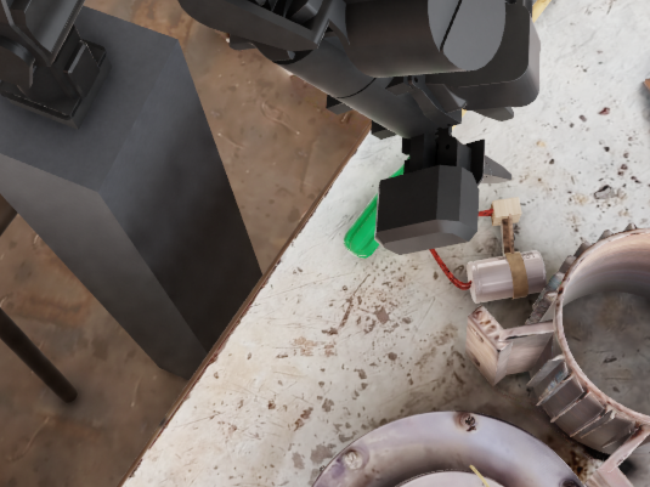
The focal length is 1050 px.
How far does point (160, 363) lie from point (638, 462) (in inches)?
37.80

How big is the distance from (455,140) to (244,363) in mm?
226

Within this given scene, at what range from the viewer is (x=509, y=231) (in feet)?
2.394

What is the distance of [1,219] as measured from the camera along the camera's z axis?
115.4cm

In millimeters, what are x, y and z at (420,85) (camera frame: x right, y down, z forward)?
(53, -87, 586)

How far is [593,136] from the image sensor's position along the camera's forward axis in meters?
0.776

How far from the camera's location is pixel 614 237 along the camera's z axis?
0.637 metres

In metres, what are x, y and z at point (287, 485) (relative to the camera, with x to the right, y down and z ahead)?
(-0.025, 0.163, 0.703)

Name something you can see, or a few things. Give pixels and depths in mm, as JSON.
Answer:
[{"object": "electrical component", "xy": [497, 281], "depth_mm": 713}]

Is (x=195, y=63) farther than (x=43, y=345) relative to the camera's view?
Yes

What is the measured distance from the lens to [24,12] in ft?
2.107

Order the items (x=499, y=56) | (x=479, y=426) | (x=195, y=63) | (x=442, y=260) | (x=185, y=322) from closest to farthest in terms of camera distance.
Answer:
(x=499, y=56) < (x=479, y=426) < (x=442, y=260) < (x=185, y=322) < (x=195, y=63)

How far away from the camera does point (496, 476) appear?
25.29 inches

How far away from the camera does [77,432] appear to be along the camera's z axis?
1571 millimetres

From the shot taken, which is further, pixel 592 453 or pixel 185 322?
pixel 185 322

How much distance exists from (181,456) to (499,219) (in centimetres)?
27.5

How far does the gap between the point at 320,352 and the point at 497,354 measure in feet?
0.475

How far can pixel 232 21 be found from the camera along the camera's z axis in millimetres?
525
